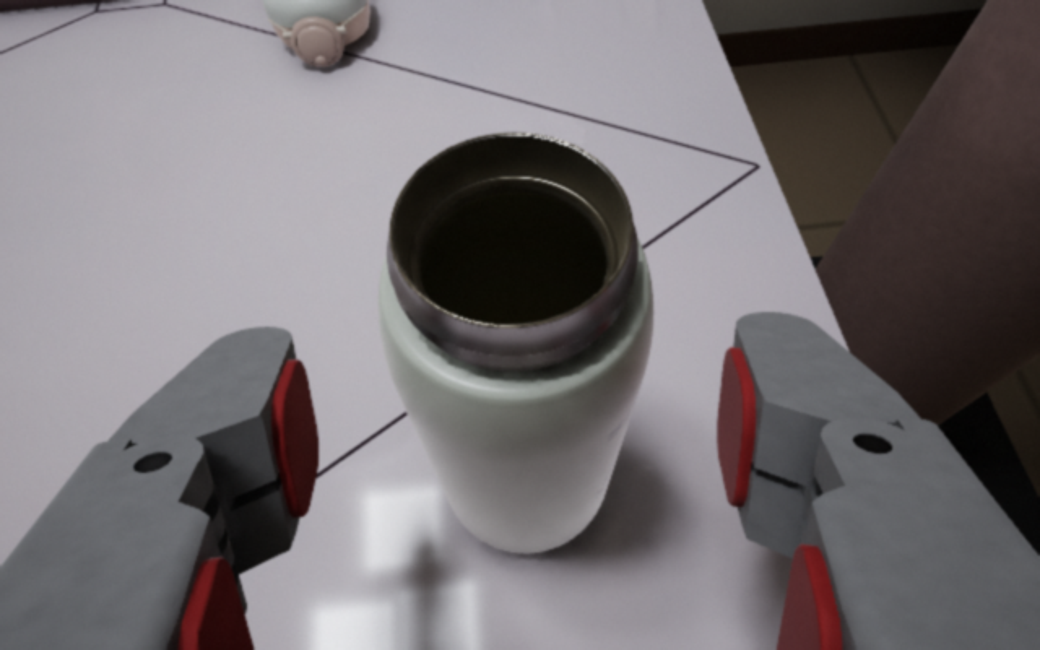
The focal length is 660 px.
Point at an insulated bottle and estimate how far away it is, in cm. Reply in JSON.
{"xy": [527, 218], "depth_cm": 16.7}
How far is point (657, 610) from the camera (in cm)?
24.3
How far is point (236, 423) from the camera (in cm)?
12.6
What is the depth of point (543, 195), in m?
0.149
